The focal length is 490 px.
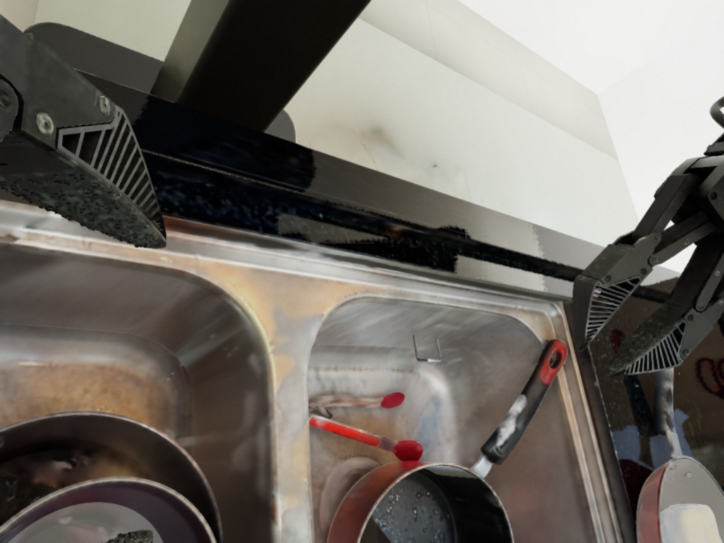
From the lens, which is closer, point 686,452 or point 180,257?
point 180,257

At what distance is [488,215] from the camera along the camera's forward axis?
506 millimetres

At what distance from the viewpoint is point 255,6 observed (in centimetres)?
59.7

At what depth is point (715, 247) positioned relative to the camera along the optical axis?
35.2cm

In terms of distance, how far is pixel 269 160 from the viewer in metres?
0.355

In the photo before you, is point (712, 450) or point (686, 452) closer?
point (686, 452)

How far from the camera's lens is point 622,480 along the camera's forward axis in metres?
0.517

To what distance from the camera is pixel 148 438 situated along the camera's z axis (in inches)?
13.34

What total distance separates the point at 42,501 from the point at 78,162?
0.232m

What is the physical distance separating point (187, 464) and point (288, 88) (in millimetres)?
569

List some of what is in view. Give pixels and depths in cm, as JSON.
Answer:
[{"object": "stainless steel double sink", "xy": [236, 254], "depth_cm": 35.7}, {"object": "red saucepan", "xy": [474, 506], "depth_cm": 54.9}]

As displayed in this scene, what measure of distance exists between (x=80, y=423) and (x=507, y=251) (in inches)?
15.99

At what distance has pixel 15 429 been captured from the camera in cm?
29.0

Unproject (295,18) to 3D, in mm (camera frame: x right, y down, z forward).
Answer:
(-84, -322, 619)

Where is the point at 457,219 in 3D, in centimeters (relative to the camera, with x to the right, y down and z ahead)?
(9.3, -5.0, 47.1)

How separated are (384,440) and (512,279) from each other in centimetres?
22.7

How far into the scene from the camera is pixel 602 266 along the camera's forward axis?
1.150 feet

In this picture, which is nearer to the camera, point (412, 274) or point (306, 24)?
point (412, 274)
